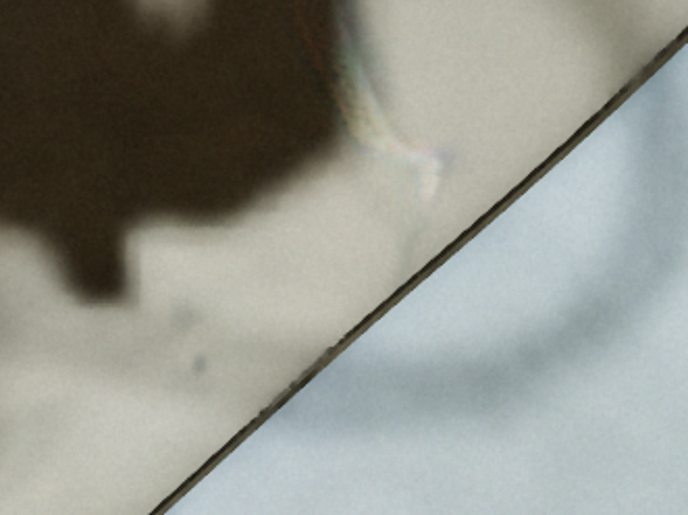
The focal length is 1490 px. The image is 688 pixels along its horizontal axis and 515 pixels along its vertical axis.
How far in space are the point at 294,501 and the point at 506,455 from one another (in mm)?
39

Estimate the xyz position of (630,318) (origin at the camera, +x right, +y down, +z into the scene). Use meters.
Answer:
(0.050, 0.011, 0.263)

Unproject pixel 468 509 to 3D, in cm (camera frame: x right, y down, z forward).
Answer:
(2.2, 4.6, 27.1)

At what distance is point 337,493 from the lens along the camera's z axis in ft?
0.876

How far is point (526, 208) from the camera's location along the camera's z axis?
25.4cm

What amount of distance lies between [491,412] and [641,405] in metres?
0.027

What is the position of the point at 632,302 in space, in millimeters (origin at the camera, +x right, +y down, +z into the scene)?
(50, 8, 262)

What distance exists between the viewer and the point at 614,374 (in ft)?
0.872

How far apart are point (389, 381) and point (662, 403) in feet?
0.161

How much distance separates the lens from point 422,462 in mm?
267

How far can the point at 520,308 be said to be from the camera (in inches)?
10.23

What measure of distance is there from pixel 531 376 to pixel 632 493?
0.031 metres

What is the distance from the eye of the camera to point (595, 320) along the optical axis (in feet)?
0.860

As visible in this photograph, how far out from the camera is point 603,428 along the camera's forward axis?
269mm

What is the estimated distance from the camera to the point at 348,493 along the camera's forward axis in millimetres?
267

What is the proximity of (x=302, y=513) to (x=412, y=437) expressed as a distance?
0.080ft

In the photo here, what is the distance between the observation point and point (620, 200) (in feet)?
0.839
